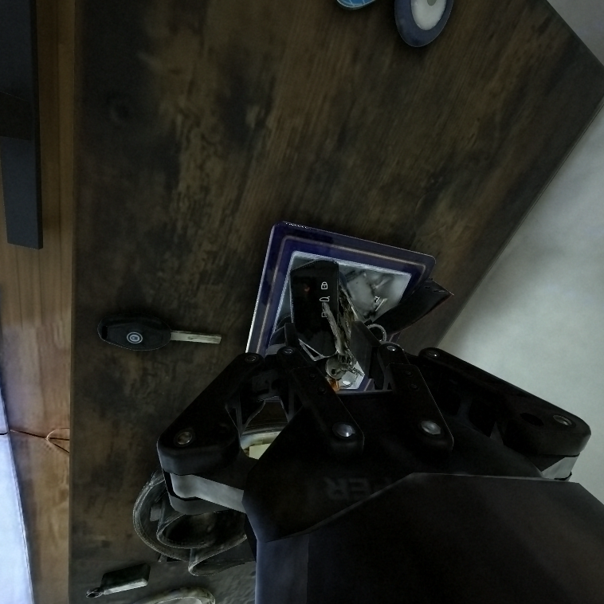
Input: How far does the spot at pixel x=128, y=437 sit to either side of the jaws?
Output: Probably 18.1 cm left.
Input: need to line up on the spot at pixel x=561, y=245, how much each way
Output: Move 22.3 cm right and 5.3 cm up to align with the spot at pixel x=561, y=245.
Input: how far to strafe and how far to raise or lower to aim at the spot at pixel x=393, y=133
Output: 5.4 cm right and 13.3 cm up to line up with the spot at pixel x=393, y=133.
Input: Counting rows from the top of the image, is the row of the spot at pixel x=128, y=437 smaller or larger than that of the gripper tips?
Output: The row number is larger for the spot at pixel x=128, y=437.
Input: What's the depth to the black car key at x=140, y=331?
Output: That's 18.9 cm.
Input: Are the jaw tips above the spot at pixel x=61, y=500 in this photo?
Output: Yes.
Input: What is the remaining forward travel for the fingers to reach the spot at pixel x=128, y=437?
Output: Looks like 4.7 cm.
